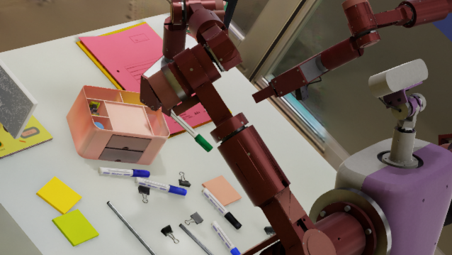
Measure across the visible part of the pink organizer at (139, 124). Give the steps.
Physical size ≈ 23.8 cm
Edges: (66, 119), (169, 133)
Size in the image = √((169 − 66)² + (133 − 119)²) = 104 px
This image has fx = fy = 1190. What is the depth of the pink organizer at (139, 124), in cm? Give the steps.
Depth = focal length × physical size ÷ size in the image = 1190 × 23.8 ÷ 104 = 272.3 cm
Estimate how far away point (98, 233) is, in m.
2.511
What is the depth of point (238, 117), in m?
2.010
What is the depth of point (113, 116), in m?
2.680
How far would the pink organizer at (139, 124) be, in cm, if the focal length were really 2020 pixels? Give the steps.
Depth = focal length × physical size ÷ size in the image = 2020 × 23.8 ÷ 104 = 462.3 cm
